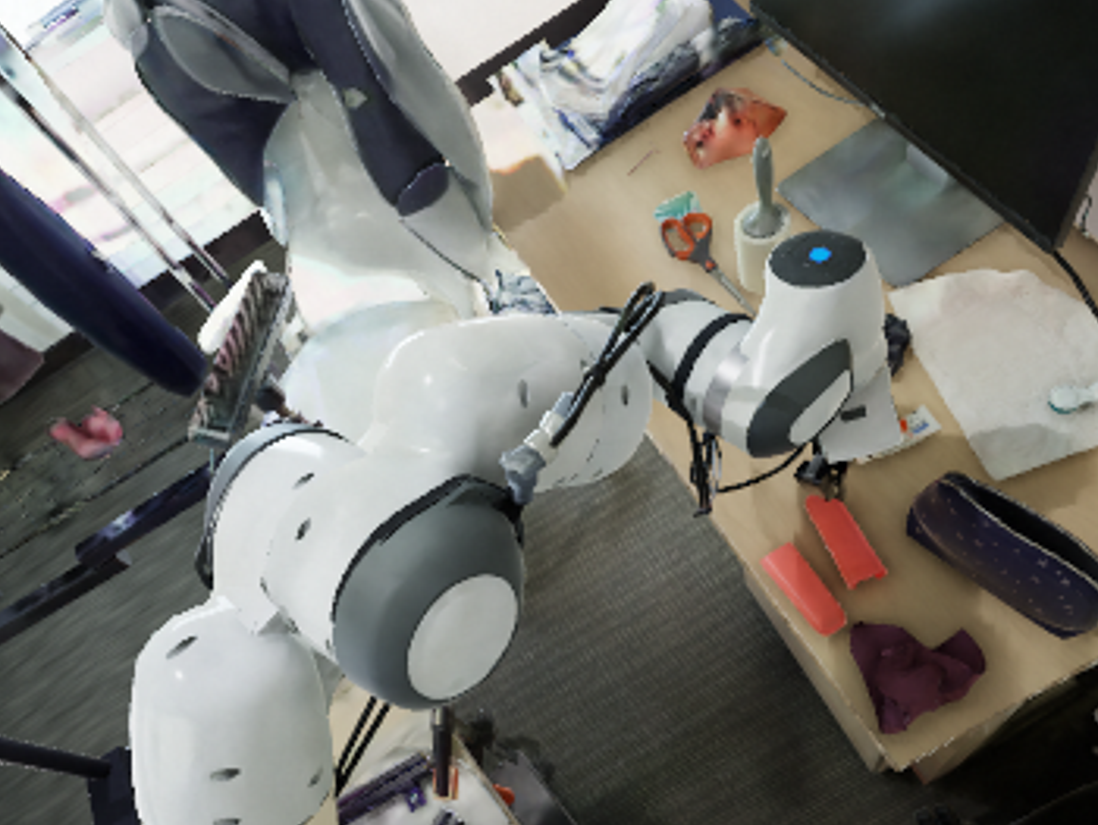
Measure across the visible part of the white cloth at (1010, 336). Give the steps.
True span ≈ 25.5 cm
Edges: (971, 269), (1079, 451)
Span in the image = √((1079 - 971)² + (451 - 269)²) = 212 px
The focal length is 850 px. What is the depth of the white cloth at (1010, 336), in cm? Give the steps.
Distance = focal length × true span / span in the image = 850 × 25.5 / 212 = 102.2 cm
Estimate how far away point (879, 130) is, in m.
1.176
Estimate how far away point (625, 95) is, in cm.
135.5
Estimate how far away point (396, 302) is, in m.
1.768
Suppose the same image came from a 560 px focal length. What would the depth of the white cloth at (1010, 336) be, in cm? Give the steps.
Distance = focal length × true span / span in the image = 560 × 25.5 / 212 = 67.4 cm
